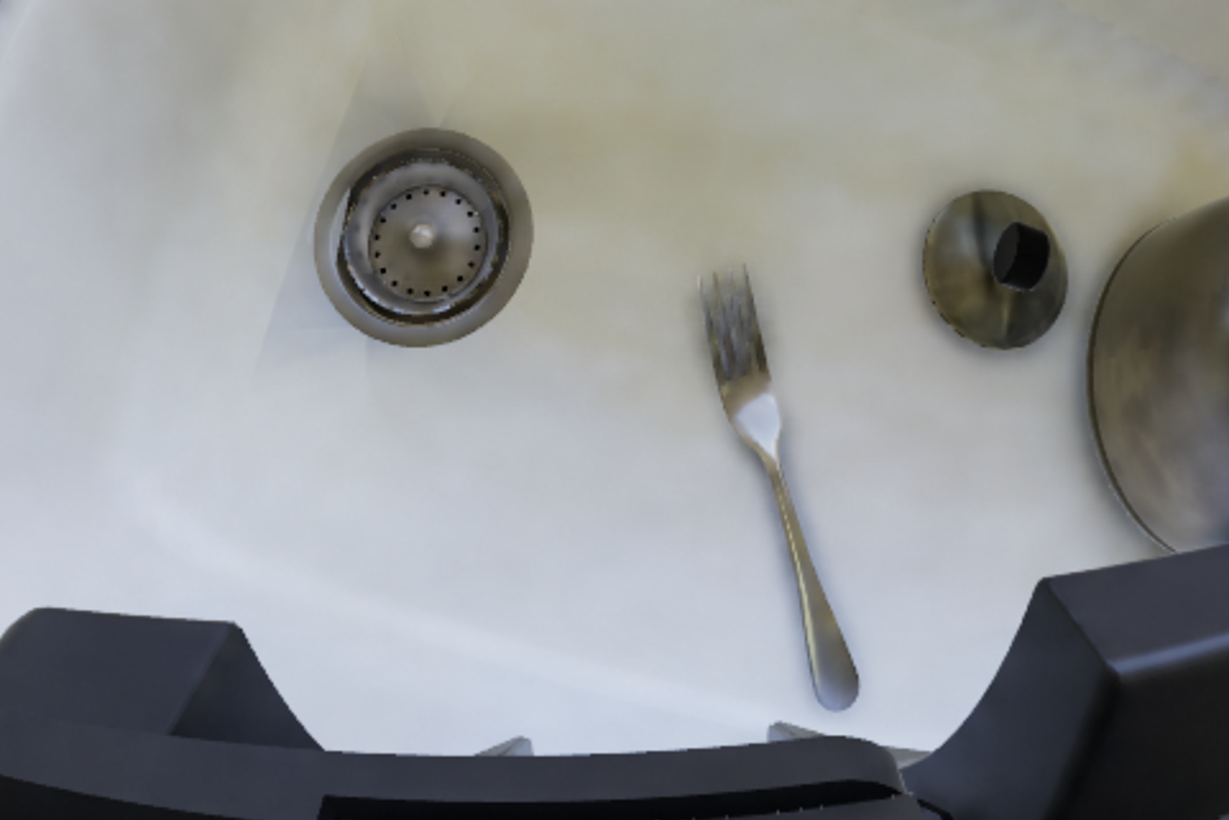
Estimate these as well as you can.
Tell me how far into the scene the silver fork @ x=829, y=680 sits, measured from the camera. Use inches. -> Around 14.3 in.
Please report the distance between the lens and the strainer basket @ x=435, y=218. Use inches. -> Around 15.8 in.
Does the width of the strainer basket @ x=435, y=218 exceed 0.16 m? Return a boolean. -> False
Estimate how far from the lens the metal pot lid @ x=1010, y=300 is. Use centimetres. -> Around 38.6 cm.
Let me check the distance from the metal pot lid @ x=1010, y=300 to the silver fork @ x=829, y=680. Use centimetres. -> Around 19.6 cm.
